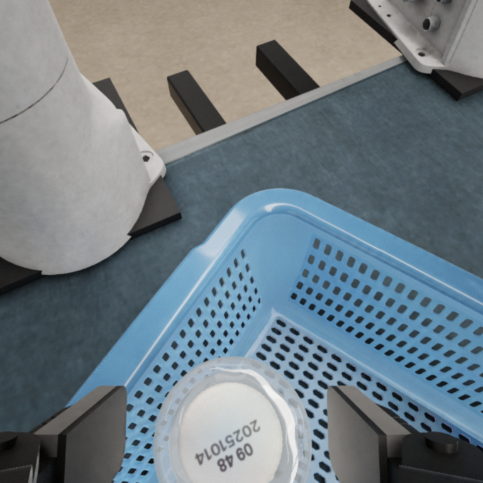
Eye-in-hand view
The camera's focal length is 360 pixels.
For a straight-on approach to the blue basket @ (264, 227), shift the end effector 2 cm right and 7 cm up.
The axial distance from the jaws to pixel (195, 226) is 22 cm.
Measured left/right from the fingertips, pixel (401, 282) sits 10 cm right.
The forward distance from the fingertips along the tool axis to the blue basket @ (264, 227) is 11 cm.
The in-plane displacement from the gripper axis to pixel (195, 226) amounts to 3 cm left and 9 cm up.
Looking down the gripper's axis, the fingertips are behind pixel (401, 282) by 10 cm.
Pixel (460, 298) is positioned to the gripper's right.
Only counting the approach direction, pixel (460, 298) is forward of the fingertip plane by 8 cm.
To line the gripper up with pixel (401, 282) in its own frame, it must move 4 cm up.
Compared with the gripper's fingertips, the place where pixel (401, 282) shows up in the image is higher.
